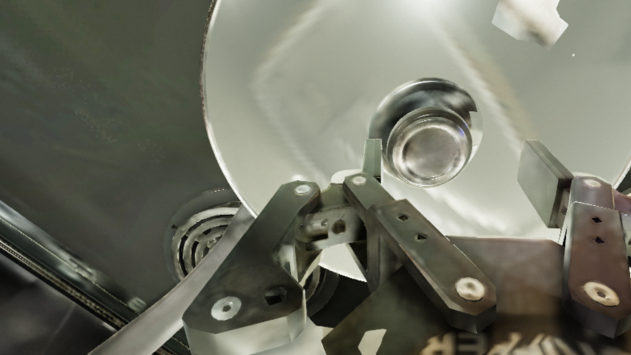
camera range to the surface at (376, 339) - 7.3 cm
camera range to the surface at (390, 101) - 17.6 cm
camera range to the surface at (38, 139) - 36.3 cm
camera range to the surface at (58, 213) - 40.4 cm
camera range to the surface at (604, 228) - 8.0 cm
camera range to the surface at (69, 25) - 30.3 cm
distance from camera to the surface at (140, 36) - 29.6 cm
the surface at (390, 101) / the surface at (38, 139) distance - 33.7 cm
